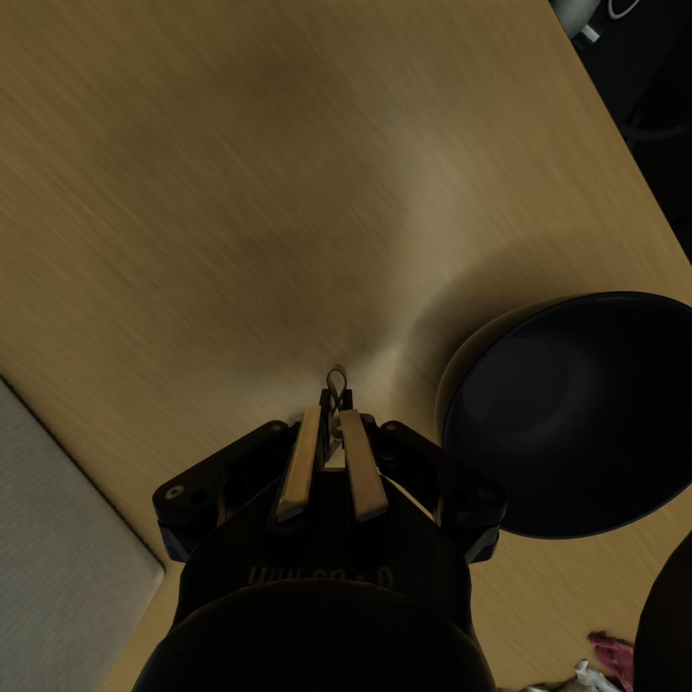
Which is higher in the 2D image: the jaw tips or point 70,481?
The jaw tips.
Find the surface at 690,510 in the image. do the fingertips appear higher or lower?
Higher.
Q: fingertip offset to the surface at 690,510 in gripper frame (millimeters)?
352 right, then 140 down, then 30 forward
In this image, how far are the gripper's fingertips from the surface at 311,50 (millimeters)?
229
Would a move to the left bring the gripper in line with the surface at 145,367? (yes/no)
Yes.
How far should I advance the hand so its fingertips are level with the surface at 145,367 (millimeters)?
42
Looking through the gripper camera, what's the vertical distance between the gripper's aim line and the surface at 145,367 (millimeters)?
9 up
